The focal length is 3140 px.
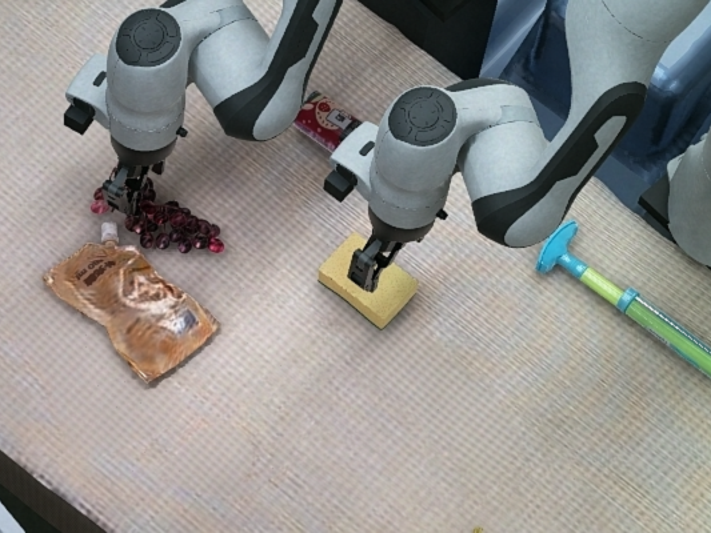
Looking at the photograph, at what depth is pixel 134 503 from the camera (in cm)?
350.0

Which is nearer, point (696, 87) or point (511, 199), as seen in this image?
point (511, 199)

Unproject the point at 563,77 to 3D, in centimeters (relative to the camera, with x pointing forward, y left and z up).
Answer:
(390.4, -25.8, 23.4)

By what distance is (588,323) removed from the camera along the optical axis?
3.654 metres

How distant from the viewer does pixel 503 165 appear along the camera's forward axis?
3.272 m

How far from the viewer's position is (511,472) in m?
3.559

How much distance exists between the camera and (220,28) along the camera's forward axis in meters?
3.384

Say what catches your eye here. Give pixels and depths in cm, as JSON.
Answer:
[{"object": "brown pouch", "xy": [155, 312], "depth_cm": 357.8}]

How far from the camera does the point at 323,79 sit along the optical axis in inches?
148.40

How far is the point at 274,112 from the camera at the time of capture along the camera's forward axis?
3.367m

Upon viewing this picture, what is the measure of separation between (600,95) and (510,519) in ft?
1.942

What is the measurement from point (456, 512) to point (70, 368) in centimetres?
46.8

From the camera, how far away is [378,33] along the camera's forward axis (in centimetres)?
380.5

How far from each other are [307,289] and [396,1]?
0.429m

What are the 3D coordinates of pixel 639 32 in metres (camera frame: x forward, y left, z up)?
(3.124, -0.282, 0.233)

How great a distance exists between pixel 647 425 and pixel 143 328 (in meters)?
0.587

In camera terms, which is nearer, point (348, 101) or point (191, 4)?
point (191, 4)

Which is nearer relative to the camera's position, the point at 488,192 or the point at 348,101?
the point at 488,192
